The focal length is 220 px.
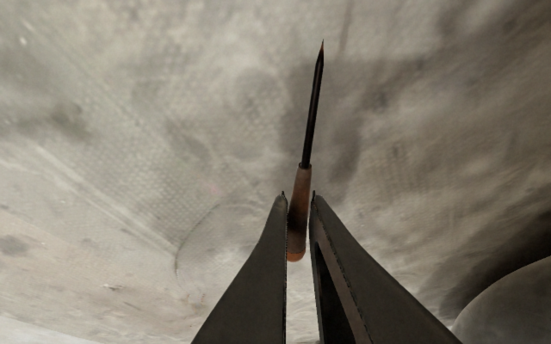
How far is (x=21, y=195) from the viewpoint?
0.146m

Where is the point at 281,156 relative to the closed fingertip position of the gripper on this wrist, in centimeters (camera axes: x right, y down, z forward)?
(-0.7, -2.4, 3.2)

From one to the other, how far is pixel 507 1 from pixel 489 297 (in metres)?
0.241

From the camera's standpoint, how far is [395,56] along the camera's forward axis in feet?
0.328

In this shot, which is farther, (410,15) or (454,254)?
(454,254)

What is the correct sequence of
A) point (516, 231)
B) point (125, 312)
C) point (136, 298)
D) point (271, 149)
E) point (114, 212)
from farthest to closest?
point (125, 312), point (136, 298), point (516, 231), point (114, 212), point (271, 149)

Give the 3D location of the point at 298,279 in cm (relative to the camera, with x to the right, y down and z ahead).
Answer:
(2.4, 11.2, 22.9)

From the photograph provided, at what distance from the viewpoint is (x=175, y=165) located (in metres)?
0.133

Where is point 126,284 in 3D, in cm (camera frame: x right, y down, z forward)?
(-15.2, 11.5, 22.5)

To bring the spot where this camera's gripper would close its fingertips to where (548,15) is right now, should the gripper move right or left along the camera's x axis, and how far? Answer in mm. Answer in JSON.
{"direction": "right", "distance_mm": 105}

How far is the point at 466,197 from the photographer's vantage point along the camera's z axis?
0.524ft

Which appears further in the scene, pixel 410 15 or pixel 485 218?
pixel 485 218

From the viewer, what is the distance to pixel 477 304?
0.709 feet

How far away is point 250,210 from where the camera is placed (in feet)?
0.524

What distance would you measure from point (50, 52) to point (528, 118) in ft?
0.785

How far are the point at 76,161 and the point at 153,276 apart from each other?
0.462 ft

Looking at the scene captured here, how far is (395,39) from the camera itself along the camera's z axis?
0.096 metres

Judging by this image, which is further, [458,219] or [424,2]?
[458,219]

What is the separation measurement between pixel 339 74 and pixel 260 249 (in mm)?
87

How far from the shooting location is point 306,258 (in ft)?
0.667

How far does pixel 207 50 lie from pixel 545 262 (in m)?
0.286

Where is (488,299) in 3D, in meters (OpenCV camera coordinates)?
(0.196, 0.118, 0.203)

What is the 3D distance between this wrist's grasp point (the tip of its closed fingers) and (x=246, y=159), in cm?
4.8

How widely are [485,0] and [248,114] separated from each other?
11.0 cm

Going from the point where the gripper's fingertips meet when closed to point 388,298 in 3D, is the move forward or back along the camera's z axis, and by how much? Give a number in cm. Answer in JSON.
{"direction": "back", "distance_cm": 5.3}

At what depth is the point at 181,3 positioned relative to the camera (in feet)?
0.281

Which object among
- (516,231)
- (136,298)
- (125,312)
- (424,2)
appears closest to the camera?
(424,2)
